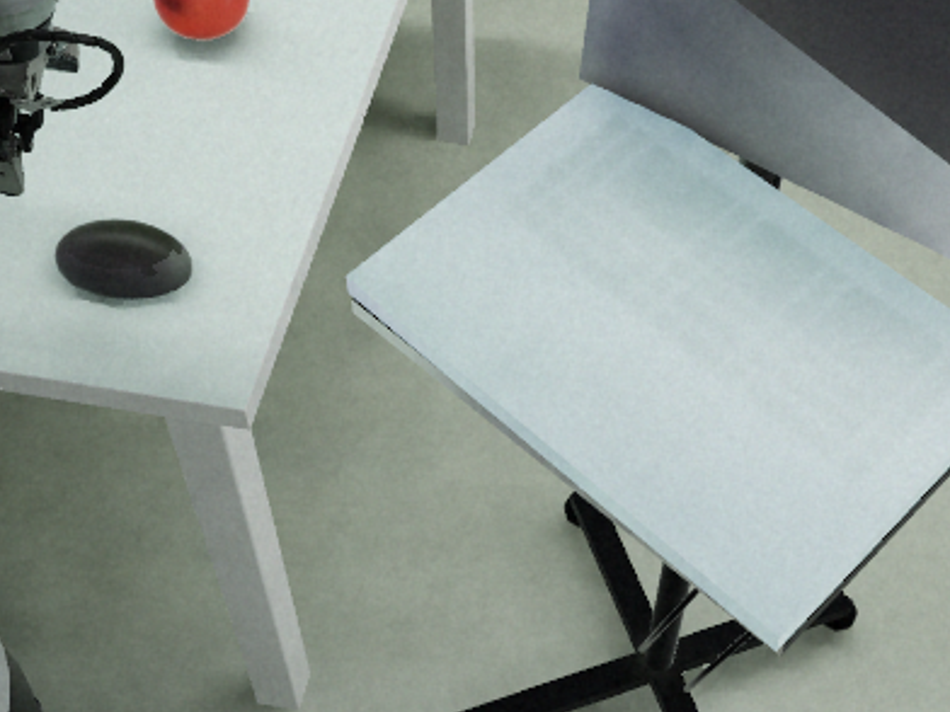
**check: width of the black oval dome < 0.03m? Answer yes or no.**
no

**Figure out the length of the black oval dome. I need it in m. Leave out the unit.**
0.094

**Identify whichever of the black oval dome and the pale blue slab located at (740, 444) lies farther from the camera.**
black oval dome

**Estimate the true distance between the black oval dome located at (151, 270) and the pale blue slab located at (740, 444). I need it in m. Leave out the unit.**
0.490

